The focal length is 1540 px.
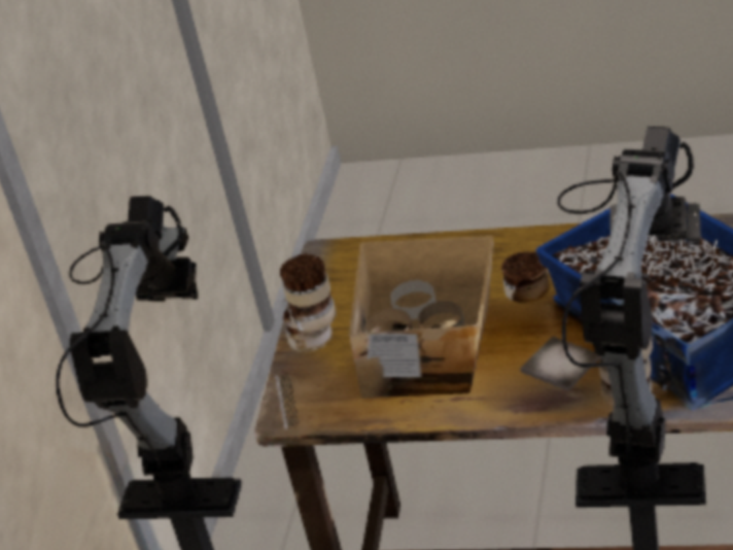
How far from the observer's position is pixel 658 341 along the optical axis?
8.832 feet

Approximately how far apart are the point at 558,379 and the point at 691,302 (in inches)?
10.87

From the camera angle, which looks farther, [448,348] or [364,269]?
[364,269]

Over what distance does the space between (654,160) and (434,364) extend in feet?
2.111

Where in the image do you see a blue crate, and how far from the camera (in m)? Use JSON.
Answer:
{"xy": [683, 370], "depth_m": 2.675}

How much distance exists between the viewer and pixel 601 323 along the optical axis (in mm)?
2287

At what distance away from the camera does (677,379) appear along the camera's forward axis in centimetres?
270.4

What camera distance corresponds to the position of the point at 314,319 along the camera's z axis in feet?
9.647

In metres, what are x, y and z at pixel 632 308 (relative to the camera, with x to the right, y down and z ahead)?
(0.387, 0.048, 2.243)

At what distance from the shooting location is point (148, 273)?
8.569 feet

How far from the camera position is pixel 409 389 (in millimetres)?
2840

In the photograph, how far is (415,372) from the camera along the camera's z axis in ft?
9.216

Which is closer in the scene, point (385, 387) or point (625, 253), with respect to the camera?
point (625, 253)

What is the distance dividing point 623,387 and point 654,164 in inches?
13.61

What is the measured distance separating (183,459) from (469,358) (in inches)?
21.26

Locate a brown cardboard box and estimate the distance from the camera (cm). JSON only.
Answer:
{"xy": [407, 368], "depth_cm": 280.5}

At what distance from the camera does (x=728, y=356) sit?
2696 mm

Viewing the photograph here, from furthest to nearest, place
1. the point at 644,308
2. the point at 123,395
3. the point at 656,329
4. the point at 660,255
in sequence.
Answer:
the point at 660,255, the point at 656,329, the point at 123,395, the point at 644,308

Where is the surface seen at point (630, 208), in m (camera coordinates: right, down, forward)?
(0.394, -0.099, 2.300)
